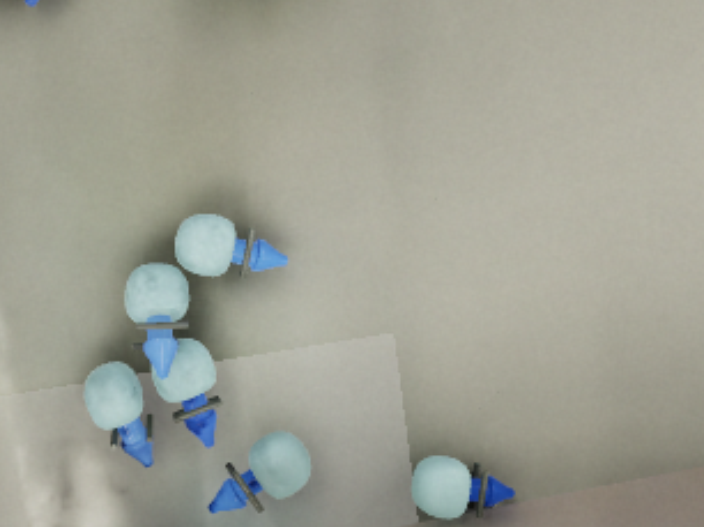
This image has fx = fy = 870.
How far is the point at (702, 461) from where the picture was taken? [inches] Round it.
Its depth is about 8 in.

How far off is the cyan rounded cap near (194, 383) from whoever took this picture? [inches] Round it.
I'd estimate 7 in.

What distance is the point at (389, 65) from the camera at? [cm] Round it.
Estimated at 19 cm.

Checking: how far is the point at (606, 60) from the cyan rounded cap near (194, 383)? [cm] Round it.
It comes to 12 cm.

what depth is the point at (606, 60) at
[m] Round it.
I'd say 0.20 m.

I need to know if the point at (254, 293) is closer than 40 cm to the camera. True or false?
true

